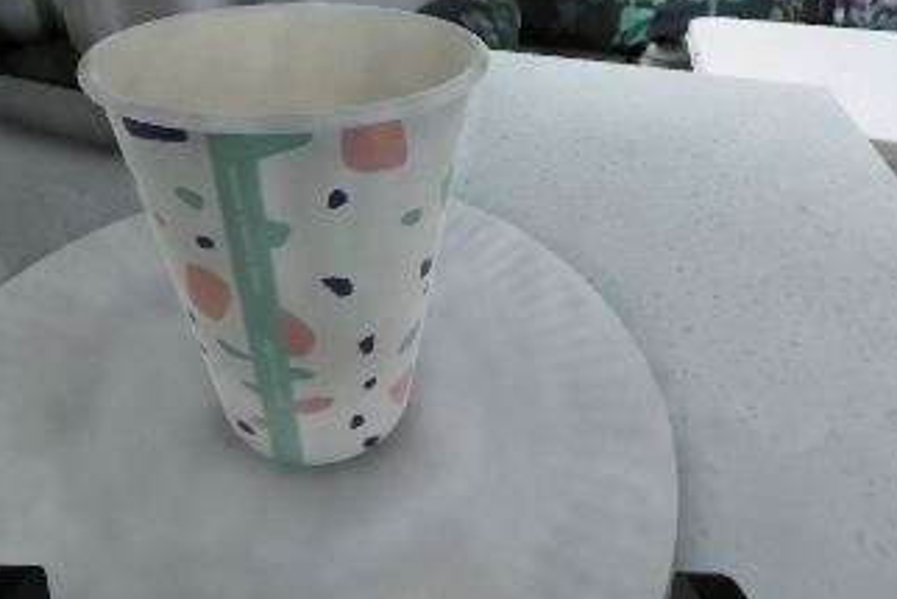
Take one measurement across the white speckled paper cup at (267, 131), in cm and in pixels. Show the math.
True size: about 10.4 cm
Endpoints: (209, 369), (299, 3)
Size in the image = sqrt((299 - 209)^2 + (369 - 3)^2) = 377 px
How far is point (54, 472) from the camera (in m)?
0.16
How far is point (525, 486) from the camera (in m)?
0.15
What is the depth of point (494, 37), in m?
1.34
